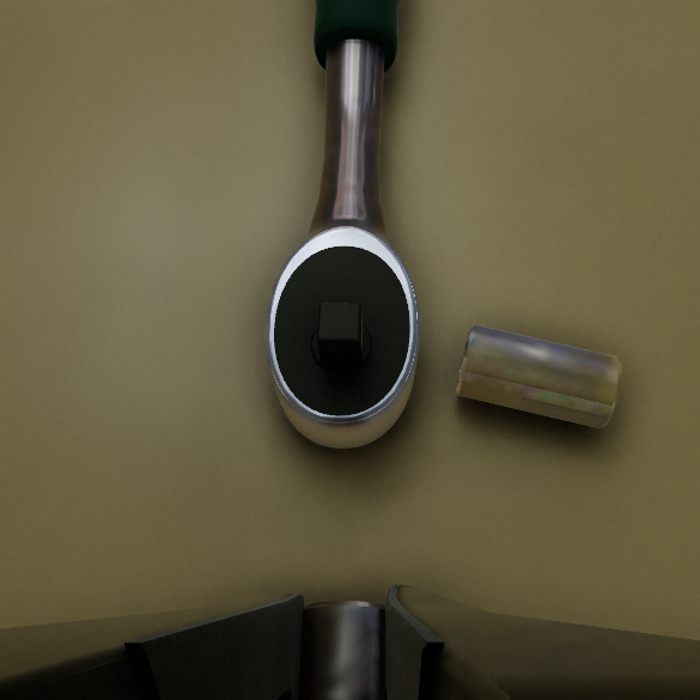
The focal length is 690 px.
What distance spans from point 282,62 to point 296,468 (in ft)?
0.306

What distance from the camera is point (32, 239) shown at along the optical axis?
132 millimetres

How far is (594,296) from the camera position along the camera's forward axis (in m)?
0.124

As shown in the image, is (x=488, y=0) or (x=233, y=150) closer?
(x=233, y=150)

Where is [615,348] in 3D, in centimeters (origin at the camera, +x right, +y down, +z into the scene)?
(4.6, 0.0, 11.9)

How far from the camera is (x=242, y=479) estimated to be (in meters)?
0.110

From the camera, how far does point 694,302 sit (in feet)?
0.402

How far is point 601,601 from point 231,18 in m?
0.144

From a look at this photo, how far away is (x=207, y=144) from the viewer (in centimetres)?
14.2

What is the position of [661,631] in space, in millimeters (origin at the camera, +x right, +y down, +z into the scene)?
(44, 40, 98)

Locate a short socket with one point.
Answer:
[568,383]

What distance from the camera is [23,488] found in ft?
0.362

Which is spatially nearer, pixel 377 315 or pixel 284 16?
pixel 377 315

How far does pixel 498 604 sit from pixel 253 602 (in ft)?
0.131

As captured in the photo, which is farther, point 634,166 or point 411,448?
point 634,166

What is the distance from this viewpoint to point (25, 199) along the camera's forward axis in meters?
0.137

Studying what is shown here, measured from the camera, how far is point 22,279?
0.420 ft

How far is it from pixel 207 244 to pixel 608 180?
8.0cm
